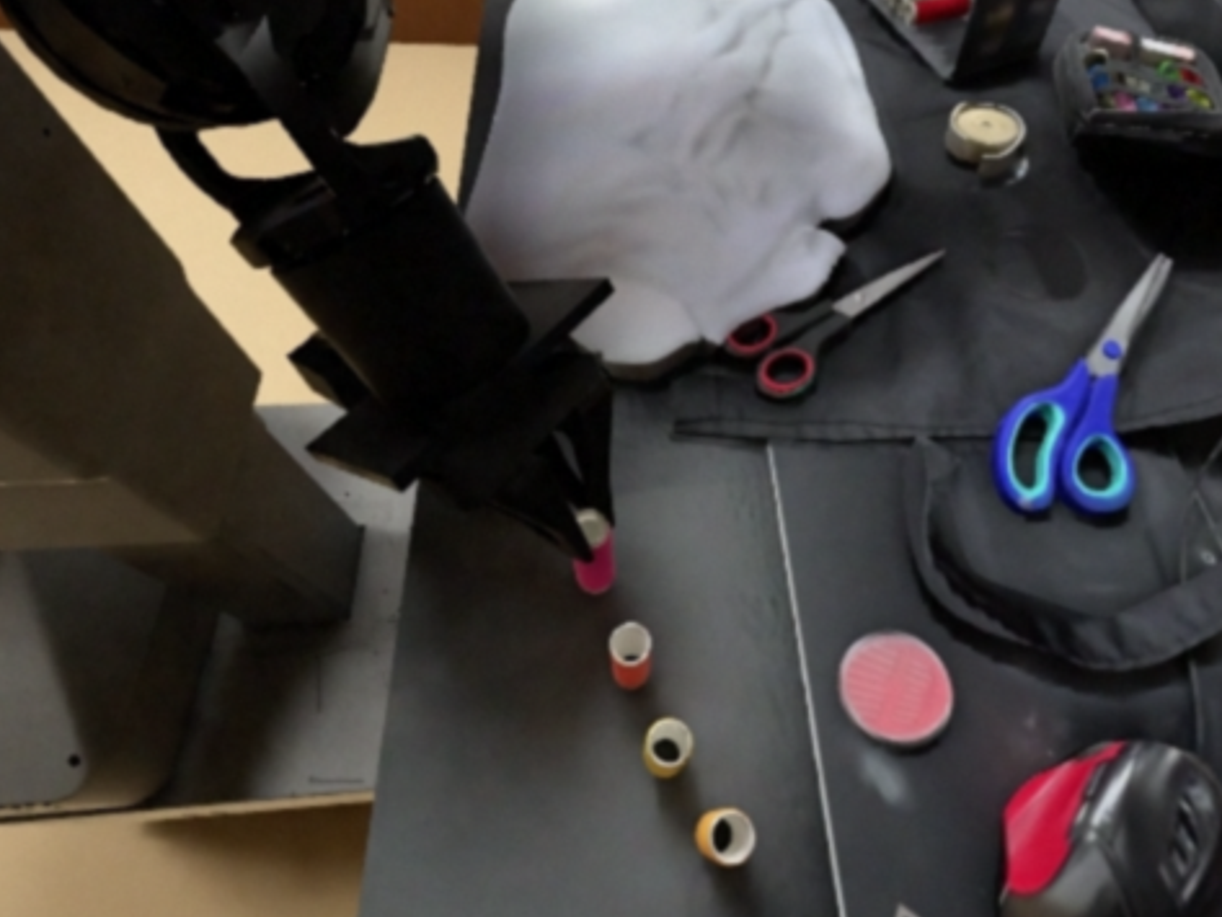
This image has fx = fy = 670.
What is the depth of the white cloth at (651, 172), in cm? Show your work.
Physical size ≈ 27.7 cm
Opposite edges: (485, 152), (875, 200)
Size in the image = √((875 − 485)² + (200 − 152)²) = 393 px
Depth = focal length × physical size / size in the image = 670 × 27.7 / 393 = 47.2 cm
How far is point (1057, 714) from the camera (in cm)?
32.8
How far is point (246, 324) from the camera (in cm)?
129.3
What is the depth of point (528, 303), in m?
0.25
